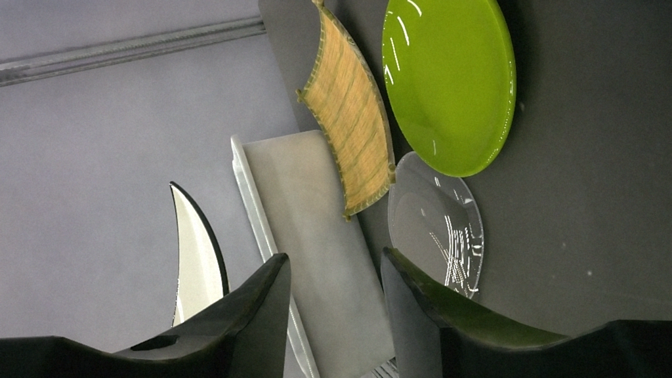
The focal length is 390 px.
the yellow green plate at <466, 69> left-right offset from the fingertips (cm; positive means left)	-9.5
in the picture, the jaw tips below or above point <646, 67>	below
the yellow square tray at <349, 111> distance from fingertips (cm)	37.6
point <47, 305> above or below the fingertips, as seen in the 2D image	below
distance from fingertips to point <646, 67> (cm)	15.7
